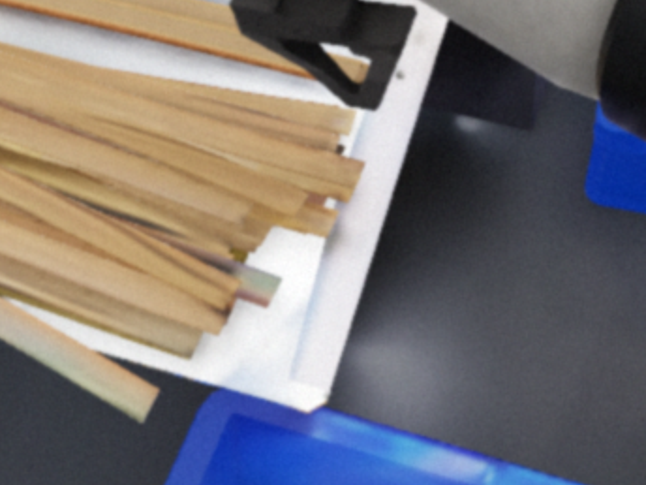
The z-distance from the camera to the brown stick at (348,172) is 60.4 cm.
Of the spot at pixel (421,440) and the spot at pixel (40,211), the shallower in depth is the spot at pixel (40,211).
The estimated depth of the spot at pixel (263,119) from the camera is 63.0 cm.
